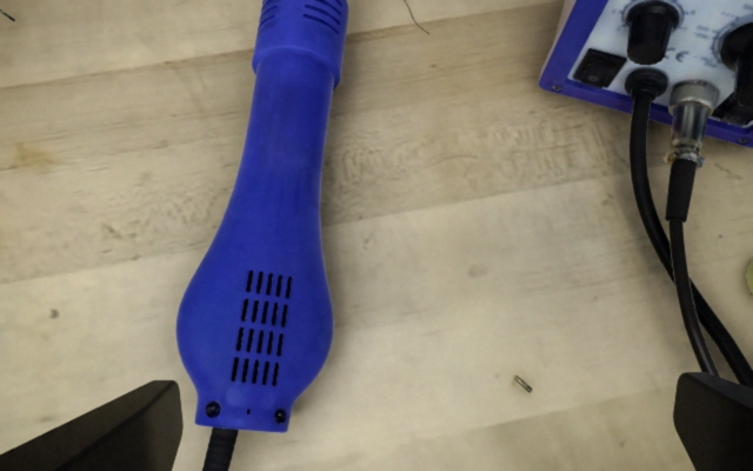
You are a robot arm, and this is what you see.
Input: Tell me whether the hand should shift up or down, as the wrist camera sees it, to point at the black cable at pixel [641, 131].
Output: Up.
Input: How far does the hand need to go straight ahead to be even with the blue hot air gun at pixel [241, 306]? A rough figure will do.
Output: 4 inches.
Input: Could you tell me the side and height adjustment to line the gripper up with the spot at [547, 130]? A rough figure will do.
Output: 3 inches to the right and 1 inch up.
